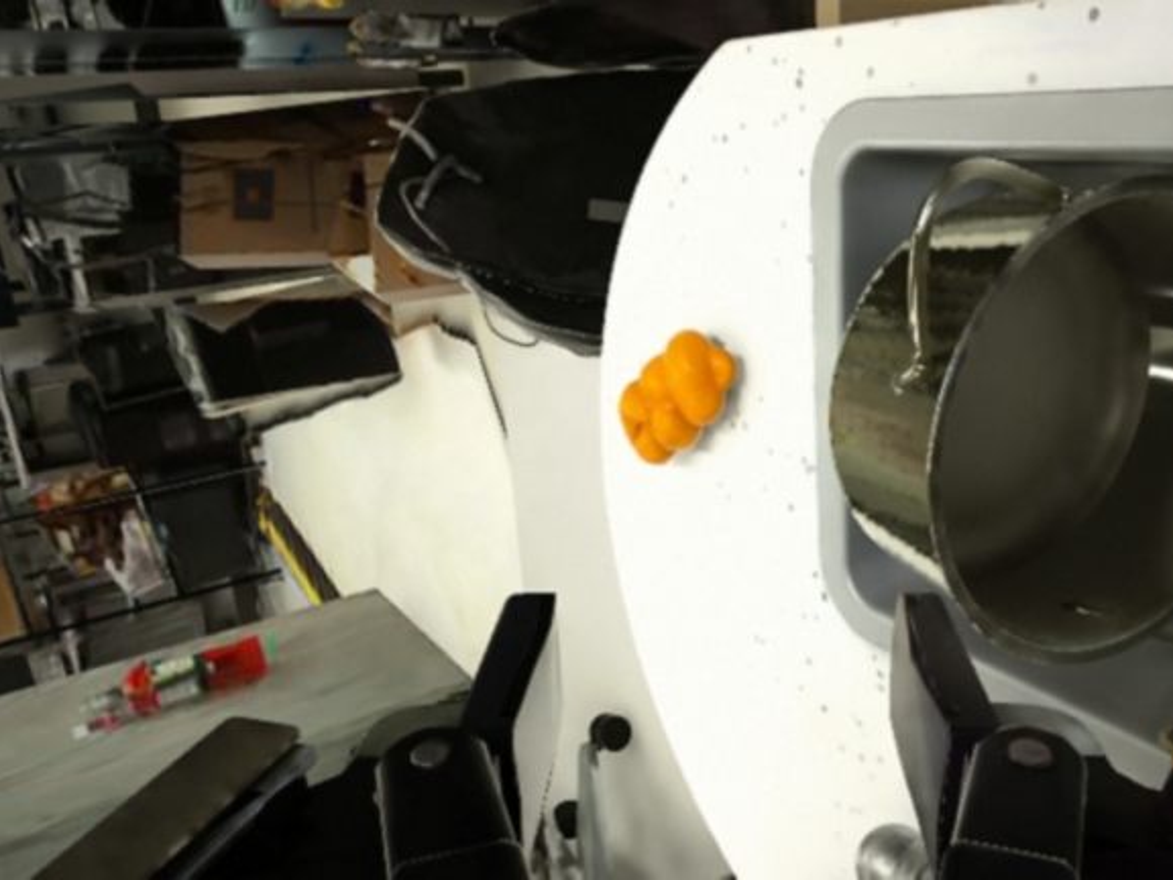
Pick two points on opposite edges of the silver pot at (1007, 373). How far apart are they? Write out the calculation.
True size ≈ 12.2 cm
Opposite edges: (1038, 661), (1080, 191)
Size in the image = sqrt((1080 - 1038)^2 + (661 - 191)^2) = 472 px
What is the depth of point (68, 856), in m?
0.095
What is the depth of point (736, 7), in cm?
106.0
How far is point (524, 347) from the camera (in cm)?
195.1
